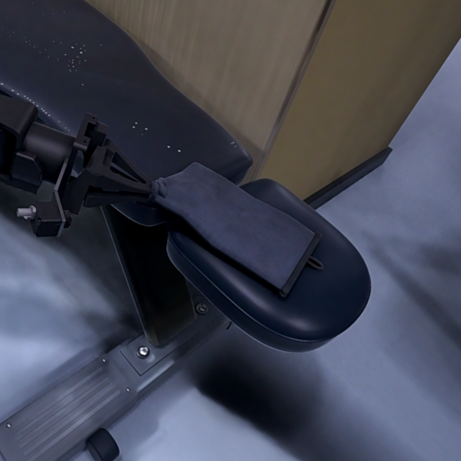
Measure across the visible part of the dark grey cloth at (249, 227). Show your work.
Physical size ≈ 19.5 cm
Opposite edges: (174, 174), (303, 266)
Apparent size = √((303 − 174)² + (266 − 174)²) = 158 px
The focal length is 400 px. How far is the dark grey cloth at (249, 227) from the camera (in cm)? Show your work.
Distance from the camera = focal length × physical size / apparent size = 400 × 19.5 / 158 = 49.4 cm
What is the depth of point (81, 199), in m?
0.443
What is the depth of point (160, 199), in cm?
47.2
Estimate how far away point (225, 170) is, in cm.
60.1
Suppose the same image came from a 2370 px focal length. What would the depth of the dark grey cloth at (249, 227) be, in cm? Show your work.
Distance from the camera = focal length × physical size / apparent size = 2370 × 19.5 / 158 = 292.5 cm
